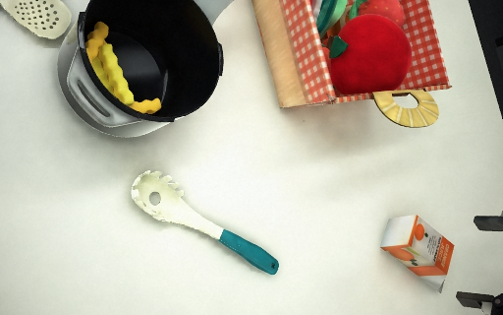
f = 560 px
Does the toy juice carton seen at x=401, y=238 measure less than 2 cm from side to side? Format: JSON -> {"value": false}
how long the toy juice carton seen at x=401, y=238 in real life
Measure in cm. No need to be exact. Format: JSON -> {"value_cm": 8}
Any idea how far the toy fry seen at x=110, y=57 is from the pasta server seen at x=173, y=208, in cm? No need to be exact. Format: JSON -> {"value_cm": 14}
